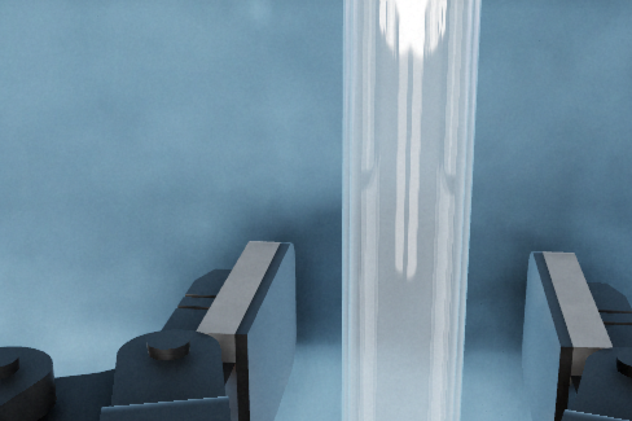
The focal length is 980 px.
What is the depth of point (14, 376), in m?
0.109
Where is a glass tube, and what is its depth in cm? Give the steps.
Location: (395, 198)
Edges: (342, 232), (469, 233)
Size in pixels = √((469 - 342)² + (233 - 232)²) = 127 px
Physical size ≈ 1.9 cm
Depth = focal length · physical size / size in pixels = 980 · 1.9 / 127 = 14.7 cm
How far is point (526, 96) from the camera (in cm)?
15.4
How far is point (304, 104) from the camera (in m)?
0.155
